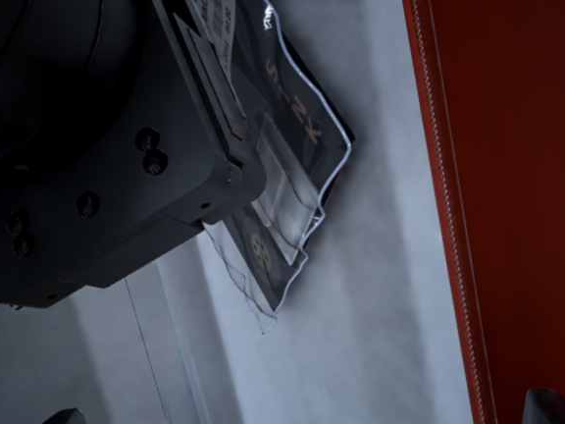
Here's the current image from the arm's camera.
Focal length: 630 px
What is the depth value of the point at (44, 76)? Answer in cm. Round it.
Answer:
Depth: 13 cm.
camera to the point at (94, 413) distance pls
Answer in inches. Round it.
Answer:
Its depth is about 24 in.
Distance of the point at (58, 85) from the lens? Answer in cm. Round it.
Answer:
13 cm, roughly.
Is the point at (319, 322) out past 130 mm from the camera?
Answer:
Yes
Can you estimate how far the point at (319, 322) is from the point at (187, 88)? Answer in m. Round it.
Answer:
Roughly 0.15 m.
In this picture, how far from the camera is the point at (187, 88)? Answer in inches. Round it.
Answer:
Estimated at 5 in.
